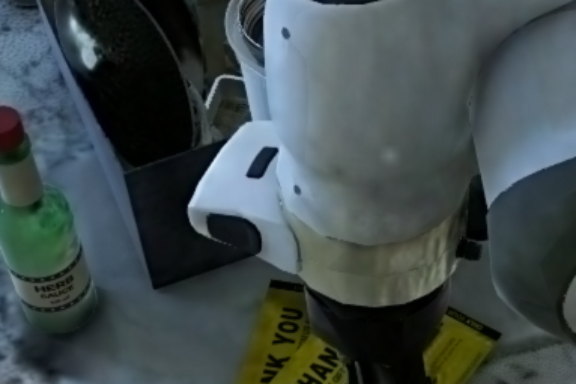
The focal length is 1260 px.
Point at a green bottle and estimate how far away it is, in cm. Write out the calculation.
Position in the image: (57, 297)
Edge pixels: (0, 246), (75, 223)
Span in the image = sqrt((75 - 0)^2 + (246 - 223)^2) = 78 px
True span: about 4.7 cm
Distance from the camera = focal length * true span / span in the image = 1260 * 4.7 / 78 = 75.9 cm
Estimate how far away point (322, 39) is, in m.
0.467
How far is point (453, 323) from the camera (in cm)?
82.6
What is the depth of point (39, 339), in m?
0.831
